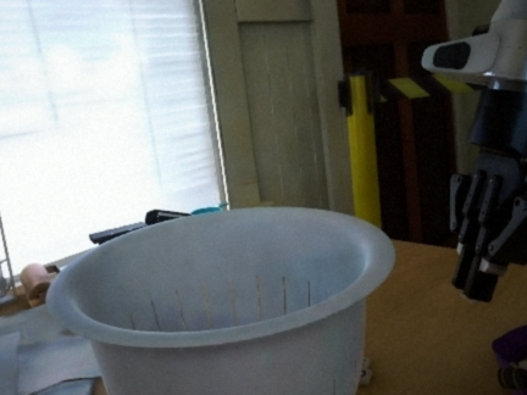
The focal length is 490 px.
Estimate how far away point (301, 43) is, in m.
1.421
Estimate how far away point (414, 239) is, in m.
1.910
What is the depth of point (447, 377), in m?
0.447
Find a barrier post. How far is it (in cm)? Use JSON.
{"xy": [365, 187], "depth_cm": 122.0}
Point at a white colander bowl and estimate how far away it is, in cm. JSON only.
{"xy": [111, 289], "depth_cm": 43.3}
